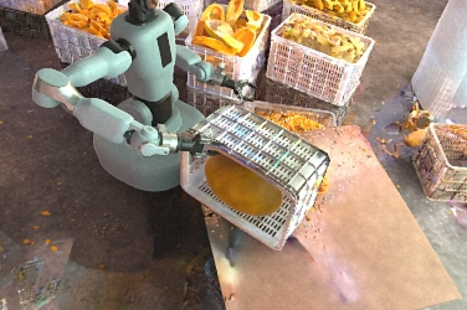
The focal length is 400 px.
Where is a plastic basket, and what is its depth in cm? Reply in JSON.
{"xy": [296, 180], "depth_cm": 141.2}
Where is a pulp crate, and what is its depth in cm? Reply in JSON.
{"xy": [329, 123], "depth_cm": 233.0}
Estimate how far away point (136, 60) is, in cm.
166.6
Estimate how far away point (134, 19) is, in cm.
162.9
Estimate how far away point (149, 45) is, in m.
1.642
